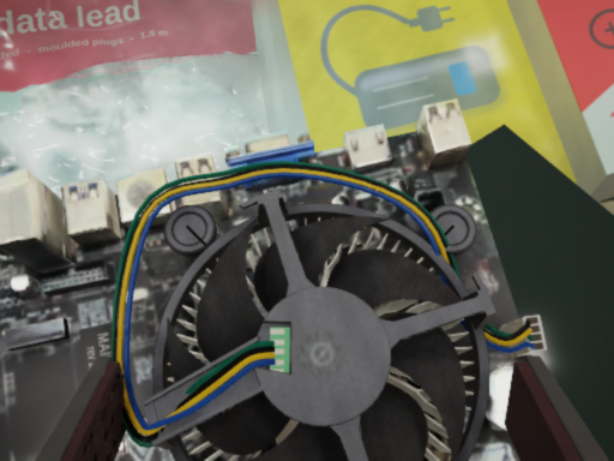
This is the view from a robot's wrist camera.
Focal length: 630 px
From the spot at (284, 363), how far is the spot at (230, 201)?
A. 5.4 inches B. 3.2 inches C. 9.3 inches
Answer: B
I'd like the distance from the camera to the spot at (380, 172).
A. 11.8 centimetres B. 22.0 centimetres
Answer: B
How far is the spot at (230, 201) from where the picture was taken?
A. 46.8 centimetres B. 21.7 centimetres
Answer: B
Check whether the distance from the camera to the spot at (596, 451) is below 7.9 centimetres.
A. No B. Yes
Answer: A
